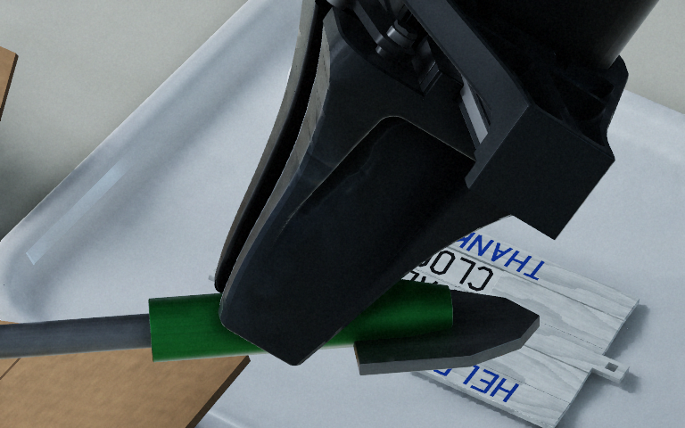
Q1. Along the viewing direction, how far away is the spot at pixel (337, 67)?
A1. Approximately 19.1 inches

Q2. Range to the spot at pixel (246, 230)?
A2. Approximately 21.0 inches

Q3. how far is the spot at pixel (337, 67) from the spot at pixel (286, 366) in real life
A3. Approximately 9.8 inches

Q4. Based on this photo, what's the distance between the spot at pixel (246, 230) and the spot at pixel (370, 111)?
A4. Approximately 2.3 inches

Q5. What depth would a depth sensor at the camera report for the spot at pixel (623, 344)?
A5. Approximately 28.9 inches

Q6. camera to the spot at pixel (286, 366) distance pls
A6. Approximately 28.5 inches

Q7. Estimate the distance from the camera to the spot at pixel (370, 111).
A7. Approximately 19.2 inches

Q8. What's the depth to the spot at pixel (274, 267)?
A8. Approximately 20.4 inches

